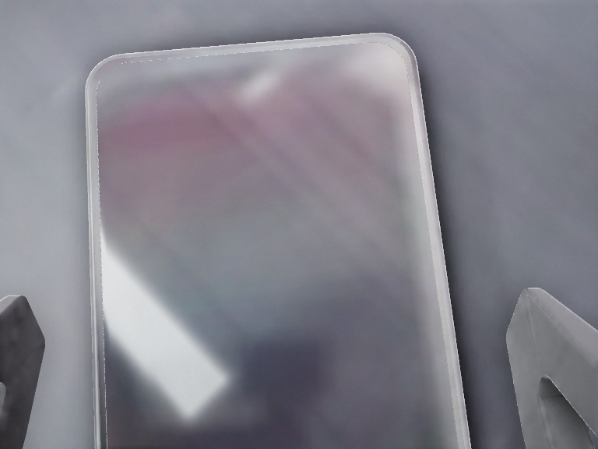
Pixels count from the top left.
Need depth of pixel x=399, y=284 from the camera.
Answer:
It's about 4.9 in away.
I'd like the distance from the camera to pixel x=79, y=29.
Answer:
I'd say 5.8 in.
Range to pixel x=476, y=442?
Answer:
Approximately 5.1 in.
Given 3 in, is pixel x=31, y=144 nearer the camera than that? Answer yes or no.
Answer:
No
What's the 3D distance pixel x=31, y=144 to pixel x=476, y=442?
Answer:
Straight line: 5.1 in.
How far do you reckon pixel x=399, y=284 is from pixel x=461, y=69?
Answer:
~2.4 in
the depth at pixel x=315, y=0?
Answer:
Roughly 5.9 in from the viewpoint.
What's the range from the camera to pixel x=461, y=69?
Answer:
About 5.8 in.
